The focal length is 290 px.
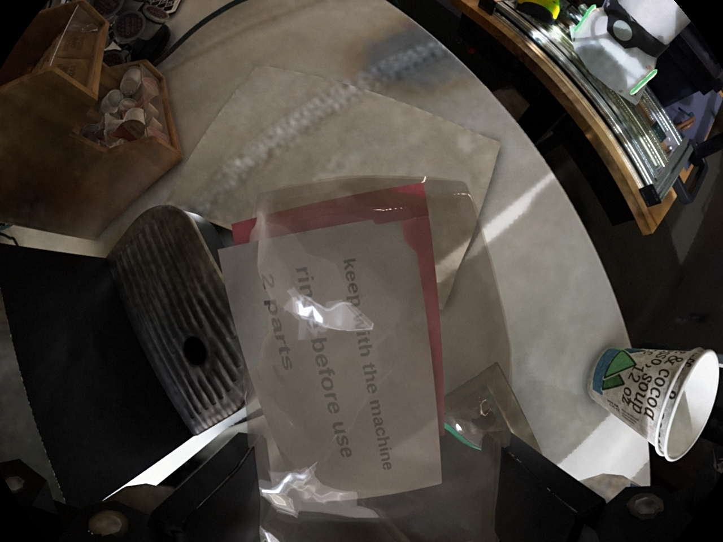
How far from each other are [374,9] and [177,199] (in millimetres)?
328

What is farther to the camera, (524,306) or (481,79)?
(481,79)

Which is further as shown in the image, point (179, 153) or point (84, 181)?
point (179, 153)

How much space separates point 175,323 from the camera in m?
0.202

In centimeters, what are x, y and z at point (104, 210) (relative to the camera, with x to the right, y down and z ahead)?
(-29.7, -7.0, 23.0)

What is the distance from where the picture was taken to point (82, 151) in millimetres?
148

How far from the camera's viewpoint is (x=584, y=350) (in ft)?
0.696

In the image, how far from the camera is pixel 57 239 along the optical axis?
0.882 ft

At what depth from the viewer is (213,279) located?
0.200 metres

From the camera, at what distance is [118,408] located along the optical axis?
14.2 cm

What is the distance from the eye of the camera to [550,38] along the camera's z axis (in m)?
0.309

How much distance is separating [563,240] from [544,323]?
0.080 m

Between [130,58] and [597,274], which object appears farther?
[130,58]

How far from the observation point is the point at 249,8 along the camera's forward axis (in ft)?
0.875

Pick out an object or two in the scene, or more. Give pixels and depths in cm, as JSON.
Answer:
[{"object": "clear plastic packet", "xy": [414, 309], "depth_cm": 4.7}, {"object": "drip plate", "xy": [160, 251], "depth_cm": 20.7}, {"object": "cream cup", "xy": [117, 96], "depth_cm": 21.2}, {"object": "patterned paper cup", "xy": [627, 380], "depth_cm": 15.0}]

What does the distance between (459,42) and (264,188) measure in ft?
2.325

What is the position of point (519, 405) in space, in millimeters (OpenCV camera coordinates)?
(144, 123, 213)

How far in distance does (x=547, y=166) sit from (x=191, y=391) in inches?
15.23
